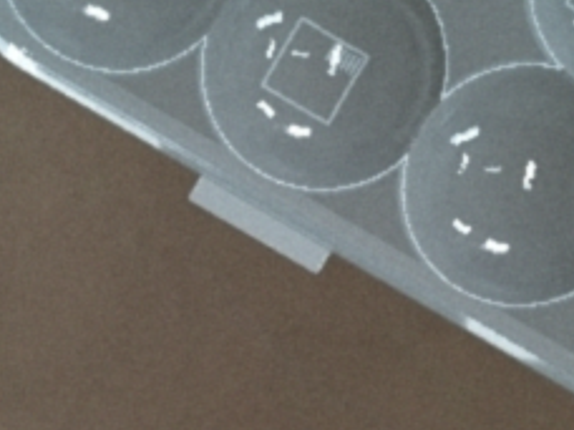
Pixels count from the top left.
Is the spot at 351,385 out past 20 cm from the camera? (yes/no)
Yes
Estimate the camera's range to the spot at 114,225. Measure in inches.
About 9.7 in
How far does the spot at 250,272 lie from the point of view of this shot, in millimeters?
About 250 mm
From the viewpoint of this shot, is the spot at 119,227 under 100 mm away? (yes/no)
No
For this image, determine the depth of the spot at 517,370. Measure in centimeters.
About 25.6 cm
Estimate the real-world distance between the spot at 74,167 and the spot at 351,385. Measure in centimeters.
About 8.0 cm
